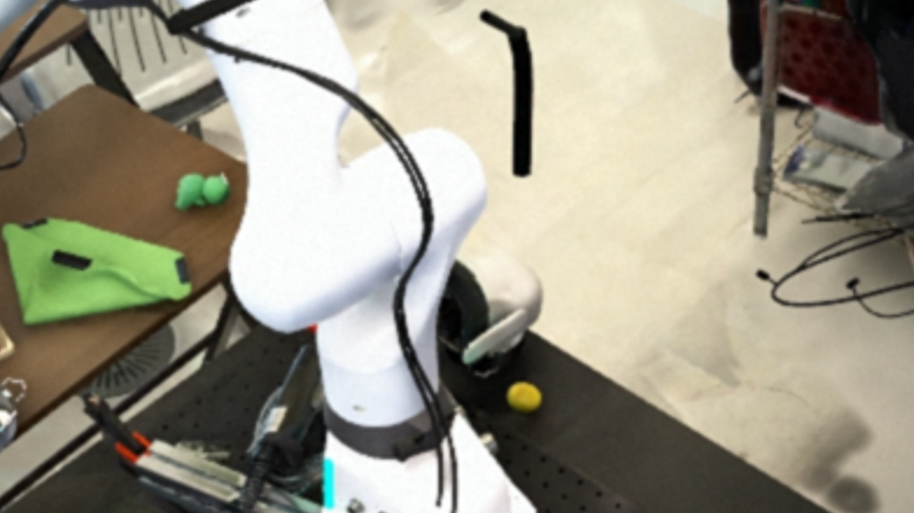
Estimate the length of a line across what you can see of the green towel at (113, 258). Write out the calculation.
Physical size ≈ 19.5 cm
Endpoints: (14, 275), (171, 249)
Size in pixels = √((171 − 14)² + (275 − 249)²) = 159 px
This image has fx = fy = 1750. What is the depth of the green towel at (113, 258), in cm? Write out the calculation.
Distance = focal length × physical size / size in pixels = 1750 × 19.5 / 159 = 214.6 cm
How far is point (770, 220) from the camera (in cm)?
318.1
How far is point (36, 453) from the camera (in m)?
2.921
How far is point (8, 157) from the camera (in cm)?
235.7
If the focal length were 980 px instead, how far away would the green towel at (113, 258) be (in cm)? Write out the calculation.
Distance = focal length × physical size / size in pixels = 980 × 19.5 / 159 = 120.2 cm
